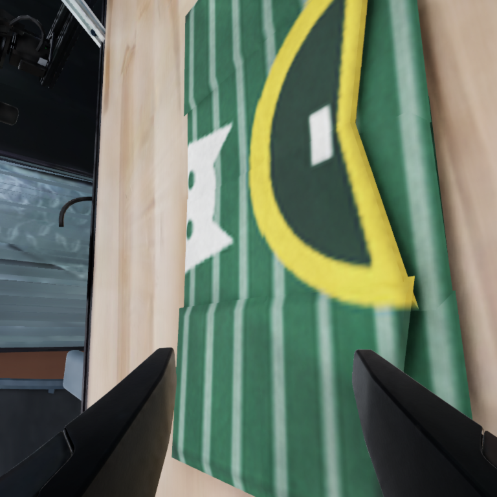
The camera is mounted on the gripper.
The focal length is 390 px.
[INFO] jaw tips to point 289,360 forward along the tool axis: 6 centimeters
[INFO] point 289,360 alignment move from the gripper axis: right by 1 centimeter / down by 4 centimeters
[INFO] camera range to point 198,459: 20 centimeters
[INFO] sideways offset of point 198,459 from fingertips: left by 3 centimeters
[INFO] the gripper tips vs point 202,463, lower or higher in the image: higher
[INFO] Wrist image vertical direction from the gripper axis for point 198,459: down
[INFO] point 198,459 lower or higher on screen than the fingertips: lower
